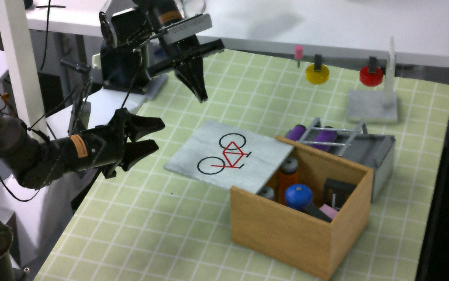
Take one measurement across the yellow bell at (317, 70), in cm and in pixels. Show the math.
Actual span ≈ 5.9 cm
Edges: (317, 54), (317, 84)
Span in pixels = 84 − 54 = 30 px
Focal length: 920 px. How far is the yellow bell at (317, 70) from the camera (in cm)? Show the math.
Distance = focal length × actual span / span in pixels = 920 × 5.9 / 30 = 180.9 cm
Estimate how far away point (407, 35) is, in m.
2.04
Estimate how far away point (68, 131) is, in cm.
153.9
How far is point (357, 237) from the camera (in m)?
1.56
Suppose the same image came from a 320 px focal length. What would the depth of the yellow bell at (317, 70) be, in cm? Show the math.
Distance = focal length × actual span / span in pixels = 320 × 5.9 / 30 = 62.9 cm
